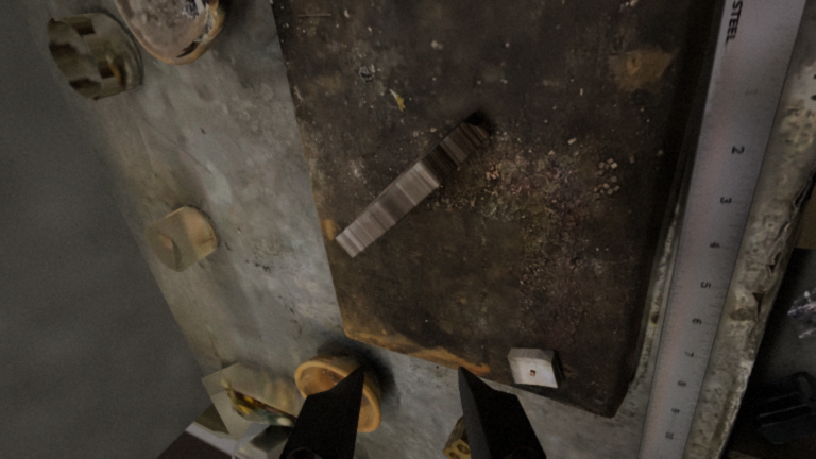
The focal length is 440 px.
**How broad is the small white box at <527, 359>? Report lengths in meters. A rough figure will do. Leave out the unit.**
0.03

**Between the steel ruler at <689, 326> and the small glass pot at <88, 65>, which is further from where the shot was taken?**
small glass pot

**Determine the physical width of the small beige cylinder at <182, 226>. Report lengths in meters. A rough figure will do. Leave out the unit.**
0.07

